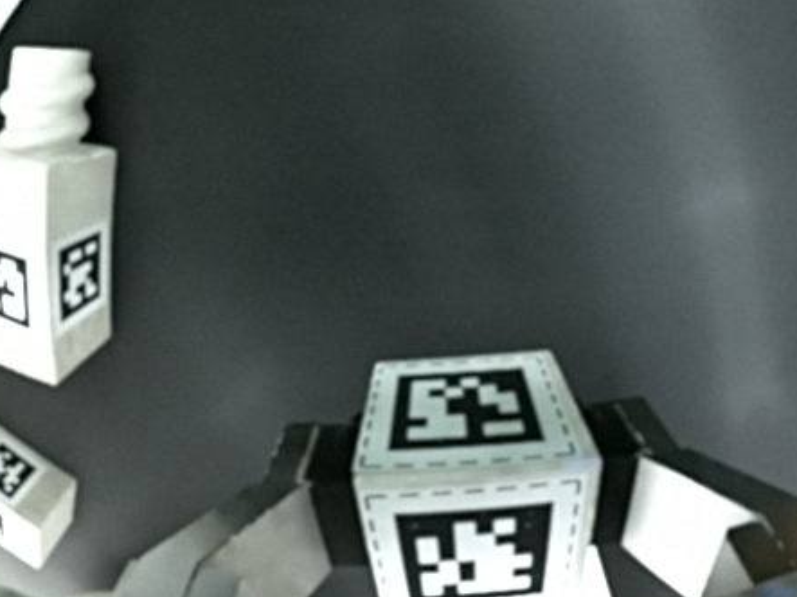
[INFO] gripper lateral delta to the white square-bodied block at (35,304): 100 mm left
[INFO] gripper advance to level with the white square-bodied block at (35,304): 22 mm
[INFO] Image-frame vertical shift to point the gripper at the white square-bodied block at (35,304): up
